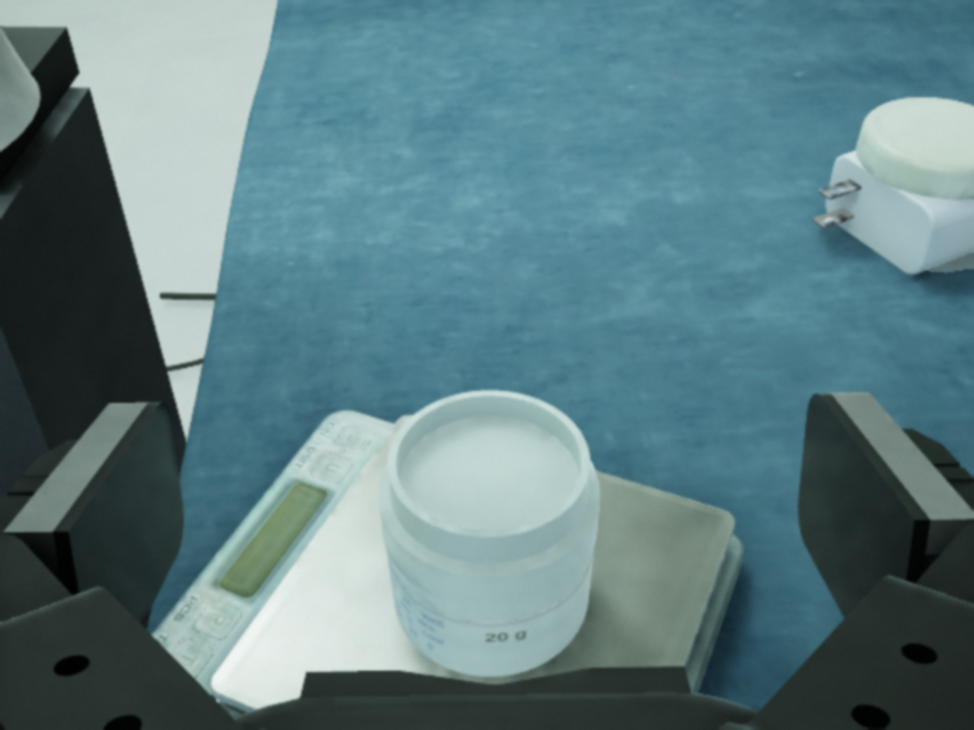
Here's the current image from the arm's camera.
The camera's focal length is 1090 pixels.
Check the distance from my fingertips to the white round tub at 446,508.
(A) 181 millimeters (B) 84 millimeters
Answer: (B)
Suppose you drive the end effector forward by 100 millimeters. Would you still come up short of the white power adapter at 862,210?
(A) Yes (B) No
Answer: (A)
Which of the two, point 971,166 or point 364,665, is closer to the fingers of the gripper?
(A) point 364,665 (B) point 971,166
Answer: (A)
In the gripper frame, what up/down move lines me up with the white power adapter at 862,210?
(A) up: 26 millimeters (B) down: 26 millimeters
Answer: (B)
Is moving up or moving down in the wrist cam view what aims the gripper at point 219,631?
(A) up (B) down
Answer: (B)
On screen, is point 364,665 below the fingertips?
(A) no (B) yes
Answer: (B)
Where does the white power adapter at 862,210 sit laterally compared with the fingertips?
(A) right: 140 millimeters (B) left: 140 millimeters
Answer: (A)
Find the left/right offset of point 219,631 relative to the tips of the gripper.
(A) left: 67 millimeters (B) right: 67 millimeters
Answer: (A)
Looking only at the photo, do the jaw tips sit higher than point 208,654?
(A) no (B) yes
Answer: (B)
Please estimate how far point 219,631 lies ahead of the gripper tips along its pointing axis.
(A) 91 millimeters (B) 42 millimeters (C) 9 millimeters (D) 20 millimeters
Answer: (A)
